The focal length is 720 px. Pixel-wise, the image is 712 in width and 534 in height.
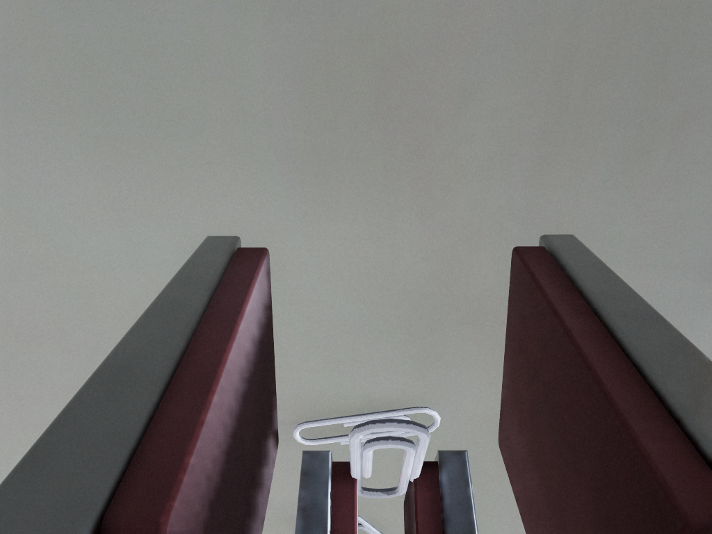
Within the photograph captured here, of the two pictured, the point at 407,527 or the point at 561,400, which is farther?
the point at 407,527

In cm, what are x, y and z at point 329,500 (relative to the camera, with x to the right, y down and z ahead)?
(-0.3, 2.7, 8.3)

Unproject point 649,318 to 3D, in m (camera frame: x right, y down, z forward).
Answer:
(0.022, 0.004, 0.053)

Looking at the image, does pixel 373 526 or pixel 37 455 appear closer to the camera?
pixel 37 455

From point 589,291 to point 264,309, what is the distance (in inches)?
1.15

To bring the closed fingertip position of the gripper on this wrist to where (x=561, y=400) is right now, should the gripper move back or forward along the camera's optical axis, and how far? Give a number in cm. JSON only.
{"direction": "back", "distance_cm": 2.2}

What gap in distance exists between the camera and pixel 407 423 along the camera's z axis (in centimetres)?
6.9

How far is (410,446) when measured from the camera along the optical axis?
0.075 m

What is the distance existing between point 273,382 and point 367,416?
0.070 metres

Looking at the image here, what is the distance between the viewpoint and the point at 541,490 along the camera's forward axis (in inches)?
2.37

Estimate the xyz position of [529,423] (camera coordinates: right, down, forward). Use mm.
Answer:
(15, 14, 64)

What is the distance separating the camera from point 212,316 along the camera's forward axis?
0.182 feet

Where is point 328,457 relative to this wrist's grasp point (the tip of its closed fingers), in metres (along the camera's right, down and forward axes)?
(-0.007, 0.014, 0.010)

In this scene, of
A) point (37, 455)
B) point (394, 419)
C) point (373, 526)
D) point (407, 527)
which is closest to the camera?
point (37, 455)

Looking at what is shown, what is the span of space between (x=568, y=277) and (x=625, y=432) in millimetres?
23

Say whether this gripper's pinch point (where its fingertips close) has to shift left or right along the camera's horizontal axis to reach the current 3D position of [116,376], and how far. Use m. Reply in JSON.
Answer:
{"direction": "left", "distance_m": 0.018}

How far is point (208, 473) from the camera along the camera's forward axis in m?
0.043

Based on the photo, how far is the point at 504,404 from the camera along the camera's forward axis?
2.98 inches

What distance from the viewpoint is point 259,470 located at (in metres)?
0.064

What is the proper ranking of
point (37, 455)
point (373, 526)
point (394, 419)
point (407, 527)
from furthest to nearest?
point (373, 526) > point (407, 527) > point (394, 419) > point (37, 455)

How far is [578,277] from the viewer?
6.1cm

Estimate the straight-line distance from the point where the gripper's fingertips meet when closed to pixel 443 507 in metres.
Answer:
0.021

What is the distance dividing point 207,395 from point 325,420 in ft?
0.334

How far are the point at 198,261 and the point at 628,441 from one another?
0.040 m

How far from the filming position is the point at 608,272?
62 mm

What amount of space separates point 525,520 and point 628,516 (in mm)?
27

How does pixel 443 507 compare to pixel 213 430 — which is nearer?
pixel 213 430
